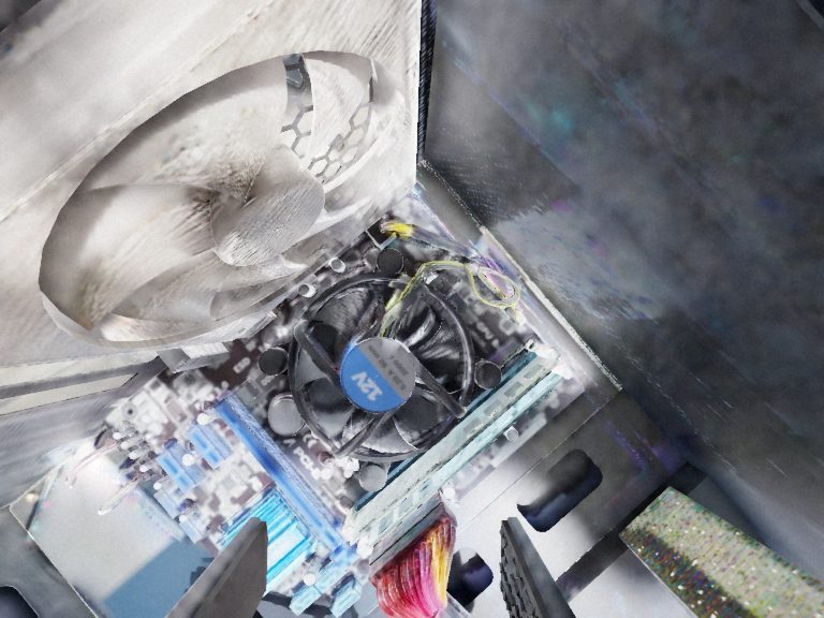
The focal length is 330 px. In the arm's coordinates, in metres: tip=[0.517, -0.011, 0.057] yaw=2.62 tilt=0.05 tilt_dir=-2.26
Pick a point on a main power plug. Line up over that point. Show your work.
Main power plug: pixel (430, 571)
Going straight down, the gripper lands at: (393, 462)
Gap right in the picture ≈ 0.018 m
Gap up in the picture ≈ -0.029 m
Picture right, in the arm's axes = (cos(yaw), sin(yaw)) = (cos(2.62), sin(2.62)) = (-0.867, 0.498)
Picture up, in the arm's axes = (-sin(yaw), cos(yaw)) = (-0.498, -0.867)
Move = gap right × picture right + gap up × picture up = 0.018 × (-0.867, 0.498) + (-0.029) × (-0.498, -0.867) = (-0.001, 0.034) m
Goal = tip + move = (0.517, -0.011) + (-0.001, 0.034) = (0.516, 0.023) m
Distance to move = √((-0.001)² + 0.034²) = 0.034 m
Lined up to begin with (within 0.02 m)? 0.034 ≥ 0.02, so no
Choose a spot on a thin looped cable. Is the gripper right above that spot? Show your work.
Thin looped cable: pixel (491, 287)
Going straight down, the gripper lands at: (393, 462)
Gap right in the picture ≈ 0.052 m
Gap up in the picture ≈ 0.099 m
Picture right, in the arm's axes = (cos(yaw), sin(yaw)) = (cos(2.62), sin(2.62)) = (-0.867, 0.498)
Picture up, in the arm's axes = (-sin(yaw), cos(yaw)) = (-0.498, -0.867)
Move = gap right × picture right + gap up × picture up = 0.052 × (-0.867, 0.498) + 0.099 × (-0.498, -0.867) = (-0.094, -0.060) m
Goal = tip + move = (0.517, -0.011) + (-0.094, -0.060) = (0.423, -0.071) m
Distance to move = √((-0.094)² + (-0.060)²) = 0.112 m
Lined up (within 0.02 m)? 0.112 ≥ 0.02, so no
